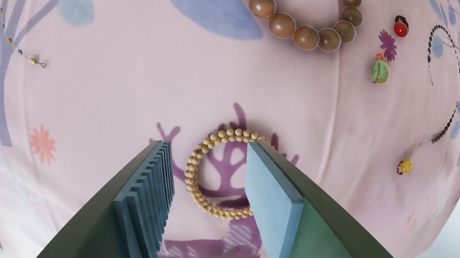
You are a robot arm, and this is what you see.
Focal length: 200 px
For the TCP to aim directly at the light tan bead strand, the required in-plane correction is 0.4 cm to the right and 0.4 cm up.
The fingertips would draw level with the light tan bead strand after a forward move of 3.8 cm.
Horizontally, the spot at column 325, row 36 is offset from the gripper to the right.
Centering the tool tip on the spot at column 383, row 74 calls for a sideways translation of 12.4 cm to the right.
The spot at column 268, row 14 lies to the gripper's right.
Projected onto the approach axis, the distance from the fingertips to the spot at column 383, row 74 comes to 2.9 cm.
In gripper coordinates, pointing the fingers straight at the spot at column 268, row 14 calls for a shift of 3.5 cm to the right and 7.8 cm up.
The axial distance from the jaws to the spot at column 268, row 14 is 3.3 cm.
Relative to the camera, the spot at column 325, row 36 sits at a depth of 9.2 cm.
